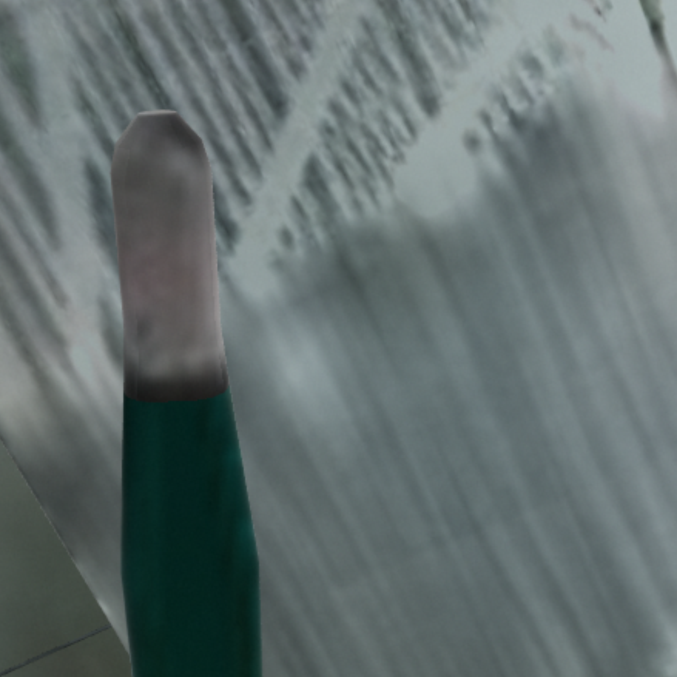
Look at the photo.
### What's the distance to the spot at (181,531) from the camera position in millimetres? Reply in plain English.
The range from the camera to the spot at (181,531) is 74 mm.

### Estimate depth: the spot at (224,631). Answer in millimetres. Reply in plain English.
Relative to the camera, the spot at (224,631) sits at a depth of 77 mm.

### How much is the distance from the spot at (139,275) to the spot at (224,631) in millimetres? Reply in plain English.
From the spot at (139,275) to the spot at (224,631) it is 23 mm.

